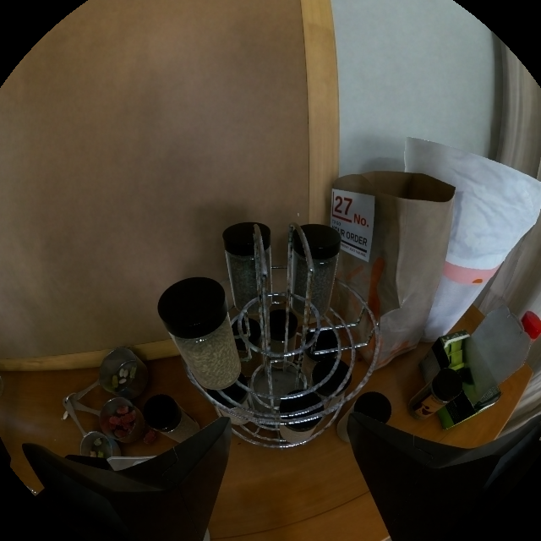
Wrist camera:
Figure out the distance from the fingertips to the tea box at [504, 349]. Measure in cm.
Roughly 32.5 centimetres.
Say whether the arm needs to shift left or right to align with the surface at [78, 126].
Left.
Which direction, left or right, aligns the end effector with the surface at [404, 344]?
Right.
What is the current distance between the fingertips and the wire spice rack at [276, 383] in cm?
Roughly 24.4 centimetres.
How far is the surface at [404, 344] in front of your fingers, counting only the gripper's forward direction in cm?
Roughly 23.1 centimetres.
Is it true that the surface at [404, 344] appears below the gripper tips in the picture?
No.
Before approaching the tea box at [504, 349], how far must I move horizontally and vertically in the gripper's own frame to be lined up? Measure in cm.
31.0 centimetres right and 3.4 centimetres down.
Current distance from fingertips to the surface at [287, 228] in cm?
Roughly 24.3 centimetres.
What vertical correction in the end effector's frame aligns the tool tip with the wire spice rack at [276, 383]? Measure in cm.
8.6 centimetres down.
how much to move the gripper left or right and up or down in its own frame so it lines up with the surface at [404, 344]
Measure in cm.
21.1 centimetres right and 4.0 centimetres down.
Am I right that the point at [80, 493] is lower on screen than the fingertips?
Yes.
